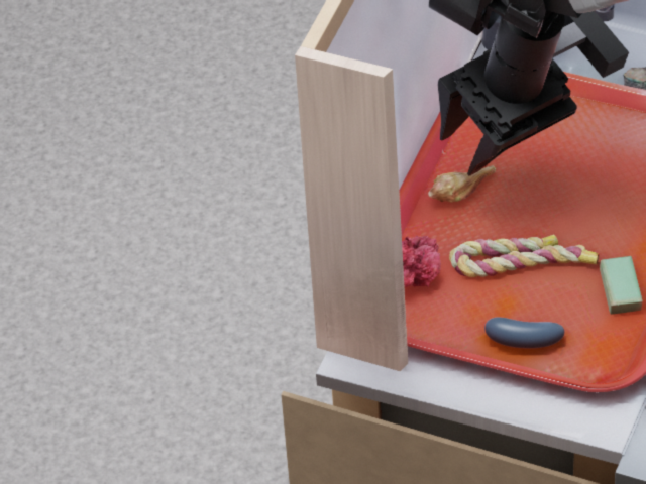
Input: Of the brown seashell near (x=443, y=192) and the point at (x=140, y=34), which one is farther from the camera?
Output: point at (x=140, y=34)
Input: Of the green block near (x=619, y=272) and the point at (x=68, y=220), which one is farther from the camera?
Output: point at (x=68, y=220)
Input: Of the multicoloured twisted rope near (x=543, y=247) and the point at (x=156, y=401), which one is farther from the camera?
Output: point at (x=156, y=401)
